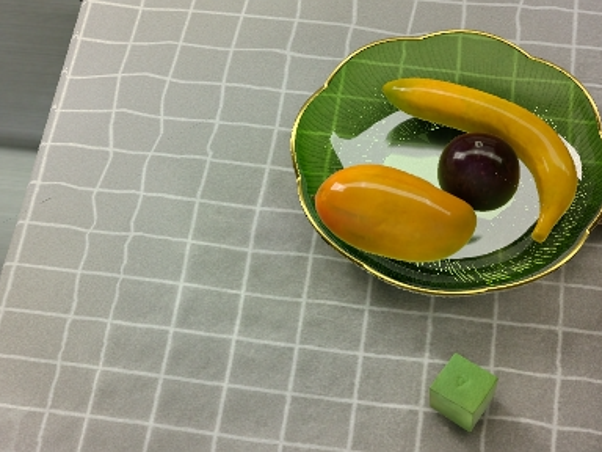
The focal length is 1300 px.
Prompt: Say the depth of the green block @ x=464, y=404. Give it in inches. Round it. Spell it out.
Response: Thirty-five inches.

Prompt: Ranking the dark purple plum @ x=480, y=149 and the surface at x=52, y=46 by distance from the camera, which comes out farther?
Response: The surface at x=52, y=46.

Prompt: What's the z-distance of the yellow banana @ x=411, y=99 from the camera in inches? Round it. Spell it out.
Response: Forty-one inches.

Prompt: please estimate depth for the orange yellow mango @ x=347, y=203
Give it in inches. Round it. Spell it out.
Response: Thirty-eight inches.

Prompt: How far from the camera would you say the surface at x=138, y=49 is in inches? Round it. Spell it out.
Response: Forty-four inches.

